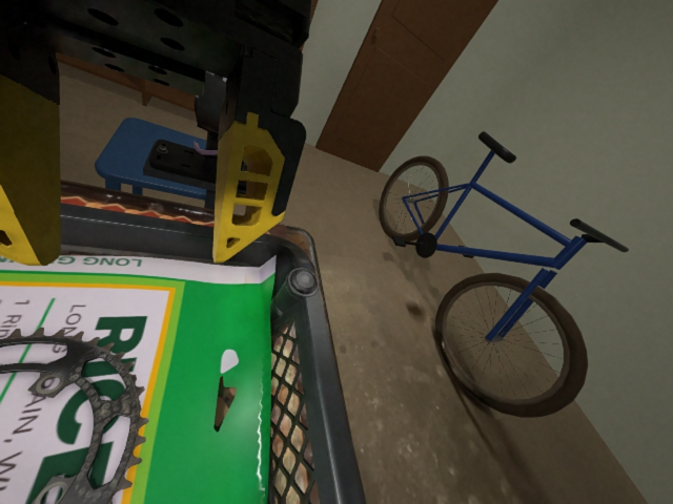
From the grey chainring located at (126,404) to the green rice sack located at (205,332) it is 7.2 cm.
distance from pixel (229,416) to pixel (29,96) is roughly 23.0 cm
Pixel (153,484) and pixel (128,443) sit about 3.3 cm from each other.
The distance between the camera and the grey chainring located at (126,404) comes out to 18.3 cm.
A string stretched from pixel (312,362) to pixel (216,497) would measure 12.0 cm.
